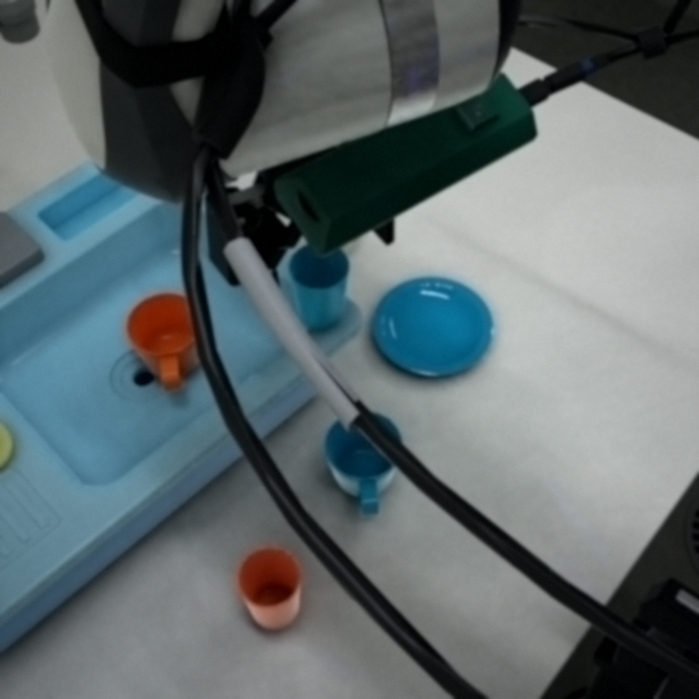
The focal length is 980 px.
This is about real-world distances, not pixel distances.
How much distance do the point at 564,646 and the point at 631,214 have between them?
0.40 meters

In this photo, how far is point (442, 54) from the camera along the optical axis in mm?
360

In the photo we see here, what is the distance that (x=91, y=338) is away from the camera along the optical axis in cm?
75.8

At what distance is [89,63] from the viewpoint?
32.3 centimetres

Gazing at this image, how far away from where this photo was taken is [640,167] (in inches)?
35.53

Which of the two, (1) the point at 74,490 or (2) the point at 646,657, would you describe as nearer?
(2) the point at 646,657

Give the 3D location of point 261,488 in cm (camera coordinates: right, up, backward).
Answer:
(-6.5, -10.3, -72.5)

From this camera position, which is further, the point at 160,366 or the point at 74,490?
the point at 160,366

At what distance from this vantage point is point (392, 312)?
0.81 metres

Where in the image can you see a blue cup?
(308,278)

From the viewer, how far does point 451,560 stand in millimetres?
692

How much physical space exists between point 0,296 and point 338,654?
1.159ft

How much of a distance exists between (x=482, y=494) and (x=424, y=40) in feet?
1.42

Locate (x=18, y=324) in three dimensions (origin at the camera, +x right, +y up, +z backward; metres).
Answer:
(-0.248, 0.019, -0.734)

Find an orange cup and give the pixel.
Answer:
(278, 569)

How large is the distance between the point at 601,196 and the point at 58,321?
19.03 inches

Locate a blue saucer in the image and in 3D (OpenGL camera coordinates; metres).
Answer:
[436,312], at (0.072, 0.030, -0.808)

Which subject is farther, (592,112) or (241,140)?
(592,112)

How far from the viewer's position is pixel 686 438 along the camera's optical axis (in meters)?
0.74

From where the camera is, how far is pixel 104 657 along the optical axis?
2.157ft
